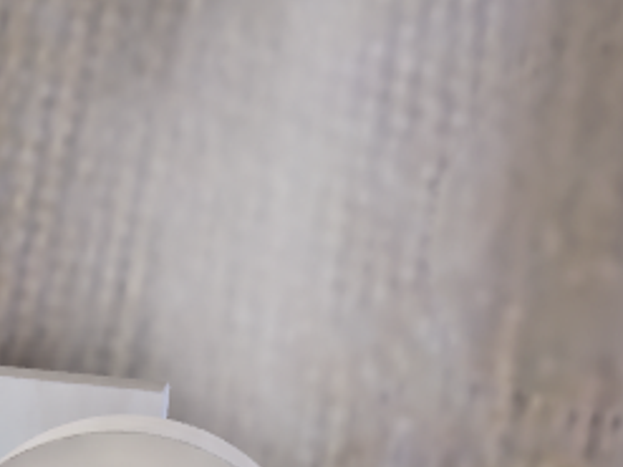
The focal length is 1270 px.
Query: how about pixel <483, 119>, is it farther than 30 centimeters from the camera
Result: No
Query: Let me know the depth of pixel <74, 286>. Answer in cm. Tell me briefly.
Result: Roughly 17 centimeters from the viewpoint.
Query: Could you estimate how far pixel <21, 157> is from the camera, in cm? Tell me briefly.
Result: Somewhere near 17 centimeters.
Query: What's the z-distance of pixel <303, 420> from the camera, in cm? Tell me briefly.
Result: Maybe 18 centimeters.
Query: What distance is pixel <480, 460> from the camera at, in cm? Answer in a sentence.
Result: Pixel <480, 460> sits about 18 centimeters away.
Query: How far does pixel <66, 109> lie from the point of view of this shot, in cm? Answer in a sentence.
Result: It's roughly 17 centimeters from the lens.
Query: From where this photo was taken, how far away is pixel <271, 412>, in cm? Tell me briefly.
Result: Estimated at 18 centimeters.
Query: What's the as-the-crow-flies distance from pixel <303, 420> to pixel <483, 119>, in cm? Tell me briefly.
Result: Estimated: 5 centimeters.
